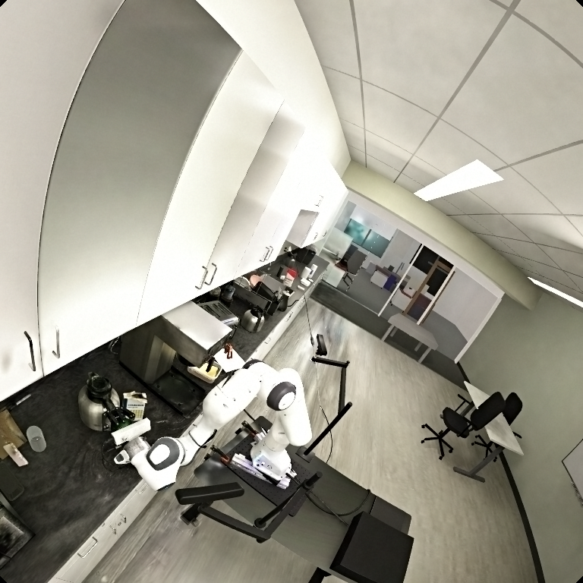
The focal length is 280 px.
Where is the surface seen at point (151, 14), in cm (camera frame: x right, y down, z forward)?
(-25.5, -50.6, 28.4)

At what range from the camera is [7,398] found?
0.637 meters

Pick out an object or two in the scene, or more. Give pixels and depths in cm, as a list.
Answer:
- cupboards (254,190): 121.6 cm
- coffee maker (149,341): 108.6 cm
- silver coffee pot (89,405): 73.3 cm

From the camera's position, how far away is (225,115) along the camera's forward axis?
0.699 meters

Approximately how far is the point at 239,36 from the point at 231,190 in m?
0.722

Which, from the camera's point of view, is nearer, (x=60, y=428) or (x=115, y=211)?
(x=115, y=211)

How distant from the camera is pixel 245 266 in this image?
1.711 metres

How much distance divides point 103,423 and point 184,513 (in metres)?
1.148

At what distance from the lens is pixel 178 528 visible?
4.001ft

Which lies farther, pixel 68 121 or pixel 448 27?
pixel 448 27

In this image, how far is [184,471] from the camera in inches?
64.07

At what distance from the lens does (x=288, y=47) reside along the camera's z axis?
45.53 inches

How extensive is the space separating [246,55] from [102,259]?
2.217 ft

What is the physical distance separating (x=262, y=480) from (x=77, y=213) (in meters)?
1.320

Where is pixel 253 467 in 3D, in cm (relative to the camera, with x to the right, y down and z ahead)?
(-18.0, 84.0, 115.5)

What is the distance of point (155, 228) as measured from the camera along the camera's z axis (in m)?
0.732

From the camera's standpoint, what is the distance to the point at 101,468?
2.387ft

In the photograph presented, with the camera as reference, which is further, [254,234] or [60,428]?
[254,234]
